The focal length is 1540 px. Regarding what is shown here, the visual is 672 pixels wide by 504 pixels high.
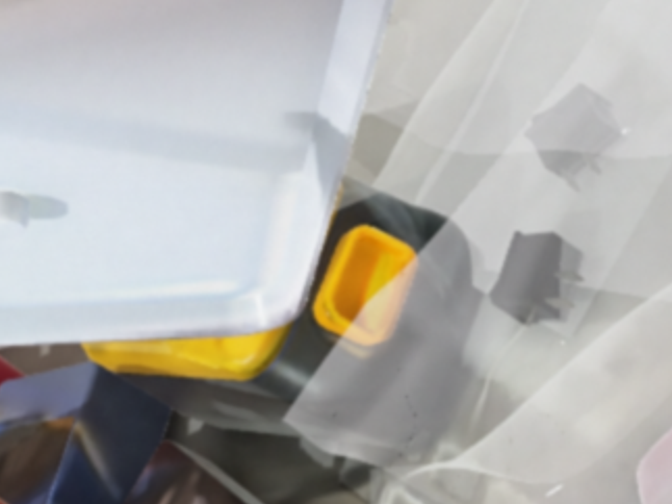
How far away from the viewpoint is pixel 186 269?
17.9 cm

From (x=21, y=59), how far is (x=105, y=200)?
1.17 inches

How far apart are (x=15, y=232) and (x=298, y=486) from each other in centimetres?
26.7

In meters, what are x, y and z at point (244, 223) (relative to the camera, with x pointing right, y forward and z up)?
(-0.010, 0.169, 0.003)

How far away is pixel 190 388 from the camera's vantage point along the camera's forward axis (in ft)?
1.353

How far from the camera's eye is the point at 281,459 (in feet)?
1.406

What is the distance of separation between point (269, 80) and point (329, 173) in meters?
0.015

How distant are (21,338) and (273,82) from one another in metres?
0.062

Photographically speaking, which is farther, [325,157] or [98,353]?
[98,353]

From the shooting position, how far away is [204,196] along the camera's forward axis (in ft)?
0.531

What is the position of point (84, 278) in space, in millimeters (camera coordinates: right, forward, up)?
(-30, 179, -3)

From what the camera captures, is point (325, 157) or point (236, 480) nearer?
point (325, 157)

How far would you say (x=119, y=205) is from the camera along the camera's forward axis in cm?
16.2

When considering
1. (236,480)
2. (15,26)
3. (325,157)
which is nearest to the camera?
(15,26)

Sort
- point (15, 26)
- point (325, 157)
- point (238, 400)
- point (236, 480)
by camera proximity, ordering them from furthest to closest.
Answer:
point (236, 480) > point (238, 400) > point (325, 157) > point (15, 26)

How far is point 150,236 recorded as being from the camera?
0.170m

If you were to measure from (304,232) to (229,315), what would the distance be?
0.026 metres

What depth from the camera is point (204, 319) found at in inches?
7.45

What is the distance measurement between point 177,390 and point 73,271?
0.247 metres

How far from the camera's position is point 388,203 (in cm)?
39.6

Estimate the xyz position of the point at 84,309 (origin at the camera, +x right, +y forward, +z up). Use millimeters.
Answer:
(-31, 187, -7)

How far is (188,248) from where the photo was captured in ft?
0.571
